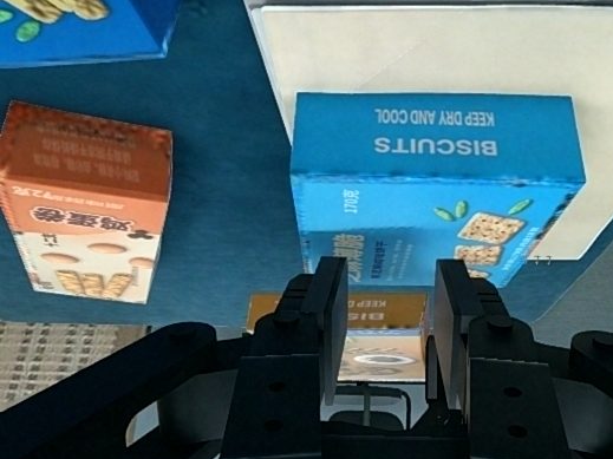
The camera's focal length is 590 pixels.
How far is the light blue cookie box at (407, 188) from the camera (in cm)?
27.8
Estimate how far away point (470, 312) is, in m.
0.123
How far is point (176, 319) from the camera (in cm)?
74.0
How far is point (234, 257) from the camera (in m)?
0.531
